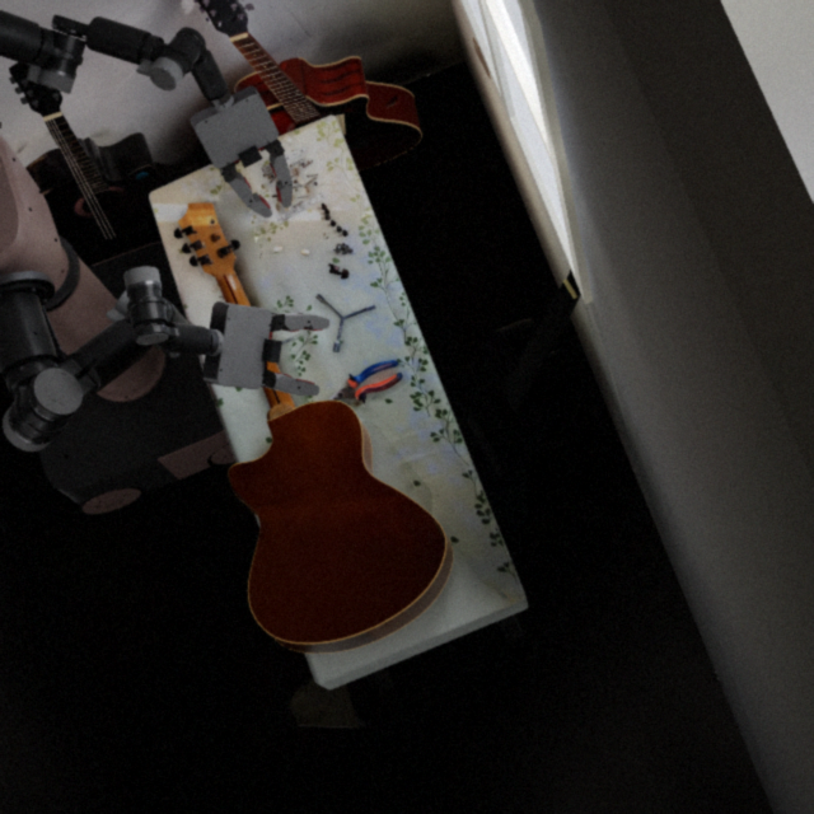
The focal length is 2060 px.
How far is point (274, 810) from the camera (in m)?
4.536
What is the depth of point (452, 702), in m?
4.542
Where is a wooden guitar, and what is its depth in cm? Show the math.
Location: (326, 588)
Endpoints: (260, 456), (393, 633)
Size in pixels = sqrt((393 - 260)^2 + (633 - 456)^2) = 221 px
Physical size ≈ 42.4 cm
Distance = focal length * physical size / size in pixels = 2060 * 42.4 / 221 = 395.2 cm
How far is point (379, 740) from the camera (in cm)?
454.3
